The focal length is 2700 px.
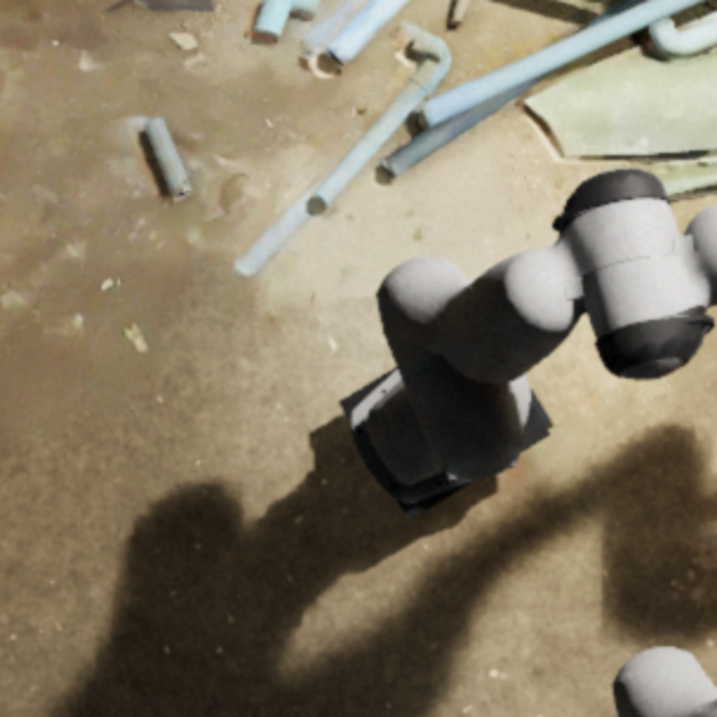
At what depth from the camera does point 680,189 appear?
3443 mm

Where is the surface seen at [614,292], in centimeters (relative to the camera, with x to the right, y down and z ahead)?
(25.6, -6.6, 269.7)

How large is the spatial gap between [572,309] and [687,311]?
12.1cm

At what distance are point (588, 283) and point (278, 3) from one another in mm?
853

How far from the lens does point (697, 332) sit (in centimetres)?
270.1

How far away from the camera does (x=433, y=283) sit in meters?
2.957

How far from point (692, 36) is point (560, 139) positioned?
0.215m

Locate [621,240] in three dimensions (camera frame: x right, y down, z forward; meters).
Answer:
(0.264, -0.118, 2.703)

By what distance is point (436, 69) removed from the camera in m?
3.414

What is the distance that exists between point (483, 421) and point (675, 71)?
71.7cm

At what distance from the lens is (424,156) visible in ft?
11.181

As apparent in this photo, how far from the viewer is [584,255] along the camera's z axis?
272.6 centimetres

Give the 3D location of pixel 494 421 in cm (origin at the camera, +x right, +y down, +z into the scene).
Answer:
(14.8, 6.9, 294.7)

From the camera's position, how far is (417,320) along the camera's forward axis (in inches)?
115.48

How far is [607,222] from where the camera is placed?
8.902 feet

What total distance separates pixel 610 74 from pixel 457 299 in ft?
2.243

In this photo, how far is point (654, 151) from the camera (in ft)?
11.272

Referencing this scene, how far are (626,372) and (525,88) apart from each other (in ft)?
2.608
